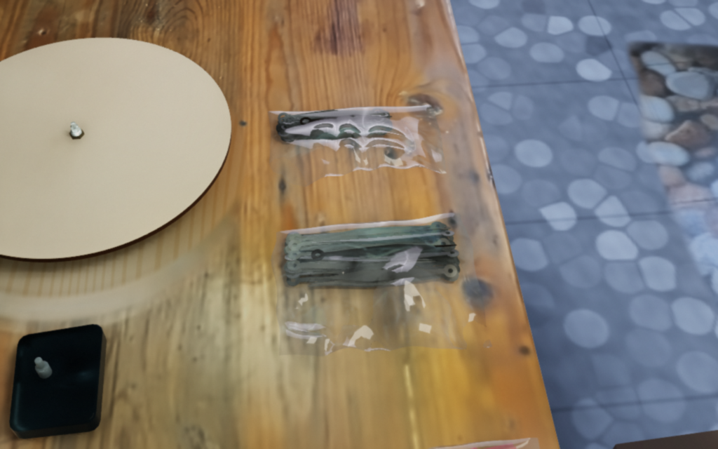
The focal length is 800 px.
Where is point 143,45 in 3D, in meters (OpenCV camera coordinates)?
(-0.164, -0.137, 0.609)

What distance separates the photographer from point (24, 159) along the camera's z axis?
1.751ft

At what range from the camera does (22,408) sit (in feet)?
1.418

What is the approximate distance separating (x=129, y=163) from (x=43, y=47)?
0.478ft

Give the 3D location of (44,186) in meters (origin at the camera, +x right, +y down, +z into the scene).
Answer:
(-0.204, -0.025, 0.519)

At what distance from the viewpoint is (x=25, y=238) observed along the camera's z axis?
493mm

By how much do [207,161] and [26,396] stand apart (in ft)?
0.612

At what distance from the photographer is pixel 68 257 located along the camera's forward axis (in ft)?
1.593

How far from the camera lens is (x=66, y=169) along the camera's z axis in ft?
1.736

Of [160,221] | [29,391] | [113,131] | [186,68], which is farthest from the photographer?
[186,68]

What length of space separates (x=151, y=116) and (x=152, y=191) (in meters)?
0.070

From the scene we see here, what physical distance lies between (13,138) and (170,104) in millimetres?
108

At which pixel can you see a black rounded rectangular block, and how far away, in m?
[52, 366], 0.448 m

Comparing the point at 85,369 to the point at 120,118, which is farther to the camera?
the point at 120,118

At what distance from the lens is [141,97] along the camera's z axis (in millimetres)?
573

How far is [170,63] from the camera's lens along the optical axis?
1.959 feet

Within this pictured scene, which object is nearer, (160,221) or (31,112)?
(160,221)

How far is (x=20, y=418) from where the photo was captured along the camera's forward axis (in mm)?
429
